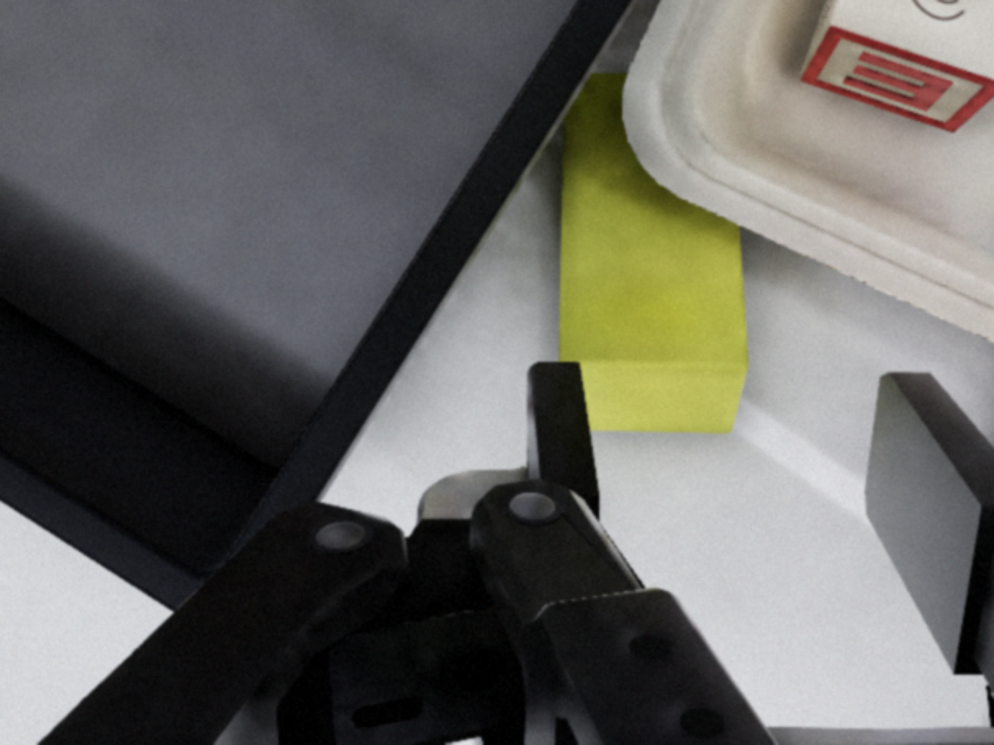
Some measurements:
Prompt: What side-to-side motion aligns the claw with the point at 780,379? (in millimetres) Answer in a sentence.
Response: Measured sideways from the fingers, the position of the point at 780,379 is 19 mm right.

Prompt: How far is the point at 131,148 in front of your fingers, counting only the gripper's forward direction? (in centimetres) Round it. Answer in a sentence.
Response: Looking down the gripper's axis, the fingertips are behind the point at 131,148 by 7 cm.

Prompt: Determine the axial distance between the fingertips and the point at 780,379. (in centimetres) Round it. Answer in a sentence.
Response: Counting only the direction the gripper points, the point at 780,379 is ahead of the jaw tips by 5 cm.

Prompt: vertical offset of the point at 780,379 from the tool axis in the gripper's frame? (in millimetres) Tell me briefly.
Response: The gripper should go 14 mm down.

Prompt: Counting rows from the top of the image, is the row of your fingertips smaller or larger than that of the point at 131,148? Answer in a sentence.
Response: The row number is larger for the fingertips.

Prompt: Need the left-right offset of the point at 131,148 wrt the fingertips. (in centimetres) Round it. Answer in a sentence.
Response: The horizontal offset in the image from the tool tip to the point at 131,148 is 10 cm left.

